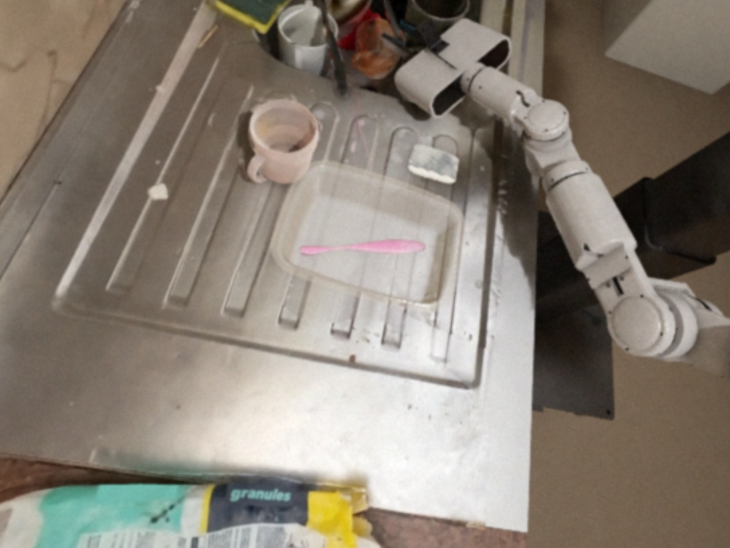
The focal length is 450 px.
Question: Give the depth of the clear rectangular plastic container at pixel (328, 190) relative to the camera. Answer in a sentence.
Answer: The camera sees the clear rectangular plastic container at pixel (328, 190) at a depth of 2.0 ft.

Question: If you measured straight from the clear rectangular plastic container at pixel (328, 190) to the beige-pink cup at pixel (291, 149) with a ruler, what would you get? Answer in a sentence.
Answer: distance from the clear rectangular plastic container at pixel (328, 190) to the beige-pink cup at pixel (291, 149) is roughly 0.3 ft

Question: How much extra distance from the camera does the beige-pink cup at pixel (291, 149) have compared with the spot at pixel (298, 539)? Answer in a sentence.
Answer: Measured from the camera, the beige-pink cup at pixel (291, 149) sits behind the spot at pixel (298, 539) by 0.4 ft.

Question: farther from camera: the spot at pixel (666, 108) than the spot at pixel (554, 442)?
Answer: Yes.

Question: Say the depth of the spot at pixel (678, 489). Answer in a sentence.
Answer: The spot at pixel (678, 489) has a depth from the camera of 4.9 ft.

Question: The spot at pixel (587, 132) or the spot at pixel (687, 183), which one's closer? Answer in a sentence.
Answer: Of the two, the spot at pixel (687, 183) and the spot at pixel (587, 132), the one nearest the camera is the spot at pixel (687, 183).

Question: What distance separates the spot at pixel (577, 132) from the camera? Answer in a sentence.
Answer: The camera sees the spot at pixel (577, 132) at a depth of 6.0 ft.

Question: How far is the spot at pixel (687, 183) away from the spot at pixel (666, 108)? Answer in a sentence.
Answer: Going straight from the spot at pixel (687, 183) to the spot at pixel (666, 108) covers 5.8 ft.

